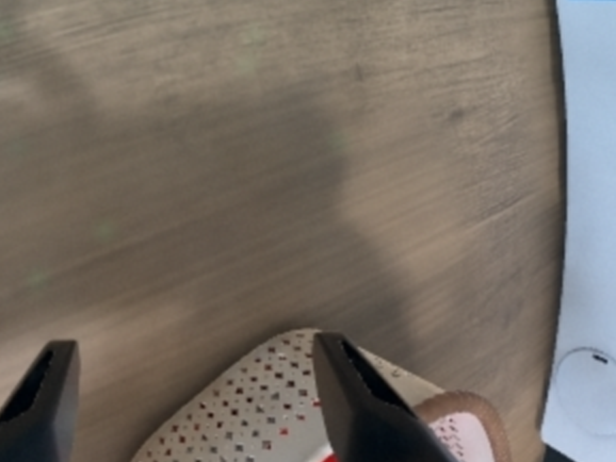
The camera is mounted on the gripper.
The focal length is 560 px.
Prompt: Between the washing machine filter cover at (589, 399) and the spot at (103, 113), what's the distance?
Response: Just about 59 centimeters.

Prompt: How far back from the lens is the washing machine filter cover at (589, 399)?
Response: Roughly 58 centimeters from the viewpoint.

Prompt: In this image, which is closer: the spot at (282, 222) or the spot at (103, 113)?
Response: The closer one is the spot at (103, 113).

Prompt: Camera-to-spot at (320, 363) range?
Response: I'd say 9 centimeters.

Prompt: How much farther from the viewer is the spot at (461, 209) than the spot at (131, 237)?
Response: I'd say 16 centimeters.

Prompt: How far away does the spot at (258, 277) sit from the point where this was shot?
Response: Its depth is about 36 centimeters.

